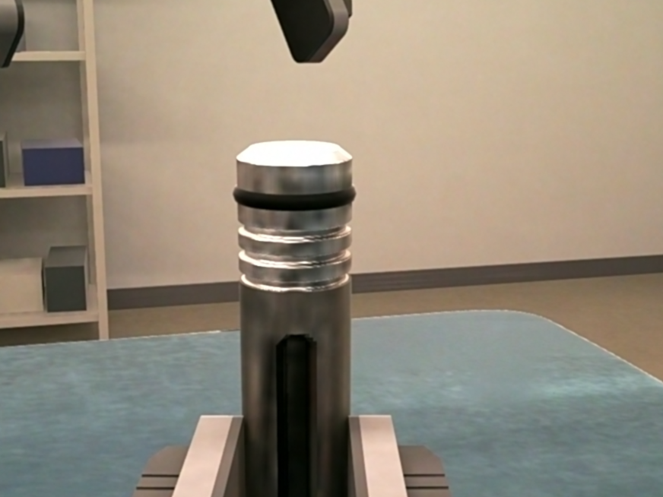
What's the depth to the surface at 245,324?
~15.6 cm.
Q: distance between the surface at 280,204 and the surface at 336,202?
~0.8 cm.
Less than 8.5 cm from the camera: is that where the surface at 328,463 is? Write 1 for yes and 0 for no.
0
